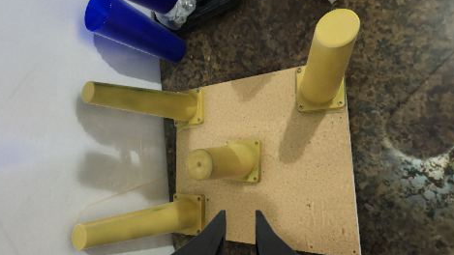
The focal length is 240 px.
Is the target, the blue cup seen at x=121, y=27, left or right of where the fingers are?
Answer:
left
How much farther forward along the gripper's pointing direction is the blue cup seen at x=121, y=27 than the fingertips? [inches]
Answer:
10.1 in
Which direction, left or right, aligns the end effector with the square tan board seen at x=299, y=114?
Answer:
right
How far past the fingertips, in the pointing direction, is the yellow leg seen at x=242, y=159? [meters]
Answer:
0.138 m
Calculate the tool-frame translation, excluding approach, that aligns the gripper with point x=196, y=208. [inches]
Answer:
left 3.1 in and down 5.9 in
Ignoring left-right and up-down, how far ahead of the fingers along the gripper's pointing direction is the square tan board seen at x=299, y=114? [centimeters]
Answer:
20.0 cm
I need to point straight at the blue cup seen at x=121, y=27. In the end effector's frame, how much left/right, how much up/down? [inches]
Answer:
left 7.1 in and up 4.7 in
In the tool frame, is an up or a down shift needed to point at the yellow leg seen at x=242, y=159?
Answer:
down
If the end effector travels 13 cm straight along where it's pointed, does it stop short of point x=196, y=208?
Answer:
yes
